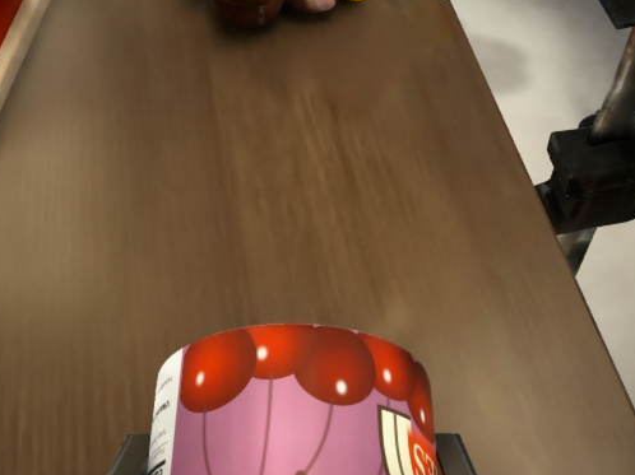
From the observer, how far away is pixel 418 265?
0.949 ft

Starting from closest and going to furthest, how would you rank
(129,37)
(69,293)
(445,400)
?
(445,400) < (69,293) < (129,37)

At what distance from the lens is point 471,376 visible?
26.5 cm

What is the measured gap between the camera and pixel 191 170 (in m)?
0.316

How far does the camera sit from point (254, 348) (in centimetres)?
17.2

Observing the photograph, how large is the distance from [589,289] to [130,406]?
3.128 ft

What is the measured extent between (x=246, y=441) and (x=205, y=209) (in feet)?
0.508

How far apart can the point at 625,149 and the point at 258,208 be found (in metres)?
0.140

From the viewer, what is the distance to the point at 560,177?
330mm

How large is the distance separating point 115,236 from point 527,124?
1.081m

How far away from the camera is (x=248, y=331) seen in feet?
0.574

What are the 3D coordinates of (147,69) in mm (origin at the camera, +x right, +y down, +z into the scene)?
(-69, -68, 348)

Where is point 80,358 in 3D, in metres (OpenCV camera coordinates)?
(-0.076, 0.039, 0.272)

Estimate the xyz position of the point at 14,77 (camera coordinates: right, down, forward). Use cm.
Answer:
(-12.2, -6.4, 34.4)

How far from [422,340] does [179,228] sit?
94 mm

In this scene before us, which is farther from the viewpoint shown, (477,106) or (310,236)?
(477,106)

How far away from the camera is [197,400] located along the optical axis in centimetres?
17.1

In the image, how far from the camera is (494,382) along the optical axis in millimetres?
263

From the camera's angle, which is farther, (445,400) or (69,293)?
(69,293)

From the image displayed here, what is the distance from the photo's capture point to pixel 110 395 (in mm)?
264

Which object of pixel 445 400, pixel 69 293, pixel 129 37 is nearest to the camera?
pixel 445 400

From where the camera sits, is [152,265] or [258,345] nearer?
[258,345]

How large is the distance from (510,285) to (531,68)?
45.36 inches
